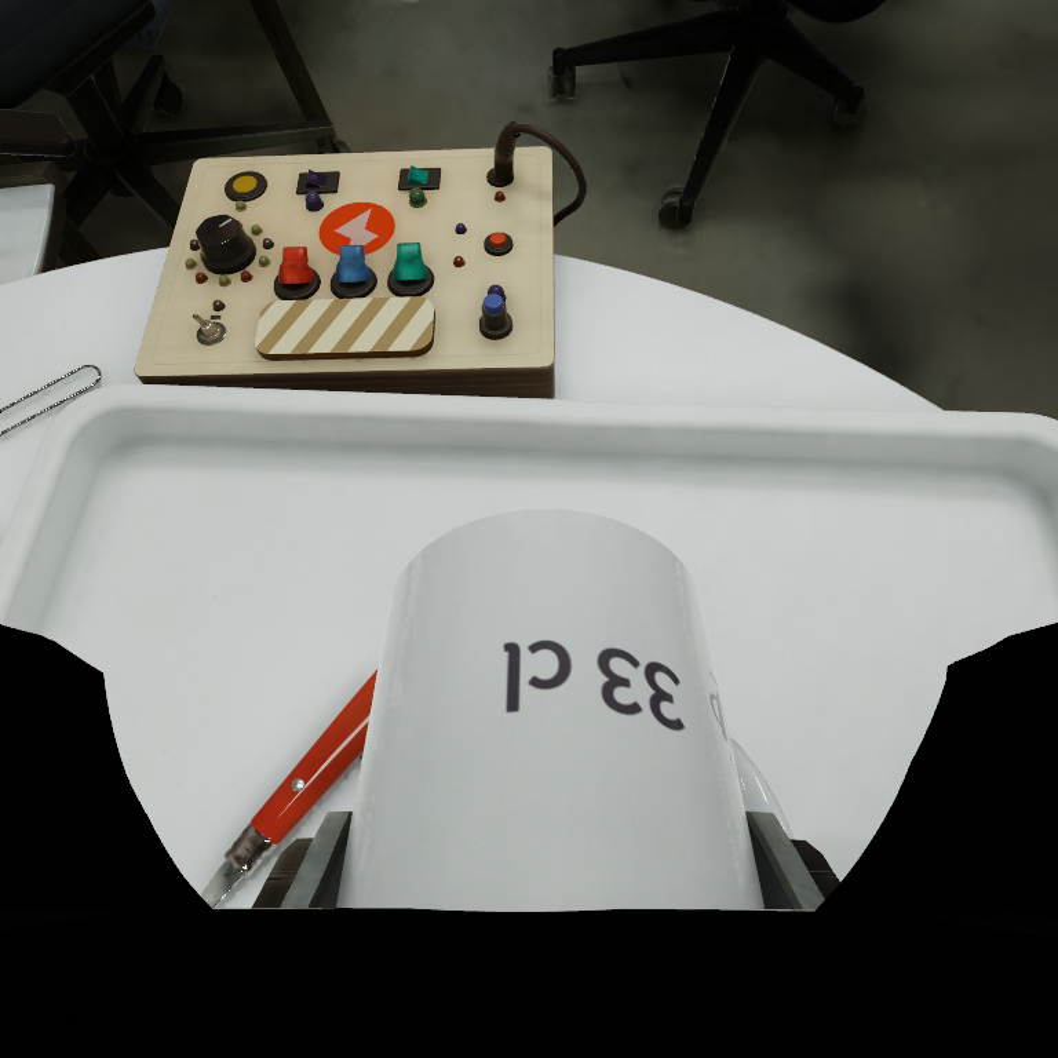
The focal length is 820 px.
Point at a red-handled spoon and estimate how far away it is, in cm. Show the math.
Position in the image: (265, 823)
Endpoints: (283, 780), (314, 805)
Span in pixels = √((314 − 283)² + (805 − 780)²) = 40 px
Real span ≈ 1.5 cm
Distance = focal length × real span ÷ span in pixels = 820 × 1.5 ÷ 40 = 30.8 cm
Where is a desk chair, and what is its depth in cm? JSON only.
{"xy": [750, 43], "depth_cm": 145.1}
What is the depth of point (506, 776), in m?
0.137
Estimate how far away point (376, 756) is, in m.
0.159
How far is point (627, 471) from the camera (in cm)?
36.8
